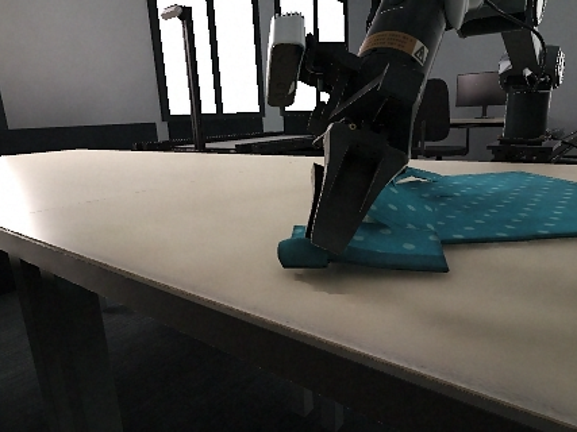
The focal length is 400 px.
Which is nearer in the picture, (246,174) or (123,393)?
(246,174)

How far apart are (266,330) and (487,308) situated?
0.391 ft

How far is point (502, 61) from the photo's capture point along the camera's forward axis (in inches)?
28.08

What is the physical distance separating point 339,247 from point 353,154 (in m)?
0.06

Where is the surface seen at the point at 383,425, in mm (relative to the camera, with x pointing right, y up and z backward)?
(265, -590, -1110)

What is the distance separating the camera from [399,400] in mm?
163

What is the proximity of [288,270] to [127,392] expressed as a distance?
1283mm

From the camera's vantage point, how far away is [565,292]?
226 millimetres

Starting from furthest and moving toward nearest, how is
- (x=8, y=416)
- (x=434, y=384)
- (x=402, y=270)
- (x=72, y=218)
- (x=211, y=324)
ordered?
(x=8, y=416), (x=72, y=218), (x=402, y=270), (x=211, y=324), (x=434, y=384)

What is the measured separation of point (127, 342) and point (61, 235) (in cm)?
137.6

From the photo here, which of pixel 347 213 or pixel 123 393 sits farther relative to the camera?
pixel 123 393

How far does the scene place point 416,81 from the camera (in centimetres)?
20.7

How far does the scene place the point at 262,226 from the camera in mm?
398

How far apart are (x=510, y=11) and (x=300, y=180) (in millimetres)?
363

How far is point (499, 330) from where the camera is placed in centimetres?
19.2

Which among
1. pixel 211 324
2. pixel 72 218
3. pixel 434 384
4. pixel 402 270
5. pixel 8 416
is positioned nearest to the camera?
pixel 434 384

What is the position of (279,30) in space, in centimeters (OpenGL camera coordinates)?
(-0.6, 11.6, -24.8)

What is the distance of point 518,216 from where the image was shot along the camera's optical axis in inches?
14.35

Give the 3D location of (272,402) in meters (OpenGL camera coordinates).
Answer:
(-0.050, -0.576, -1.227)

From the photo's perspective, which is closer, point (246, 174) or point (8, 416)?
point (246, 174)

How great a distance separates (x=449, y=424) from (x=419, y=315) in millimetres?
65

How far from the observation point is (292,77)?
280 mm

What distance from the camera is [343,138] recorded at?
0.24m
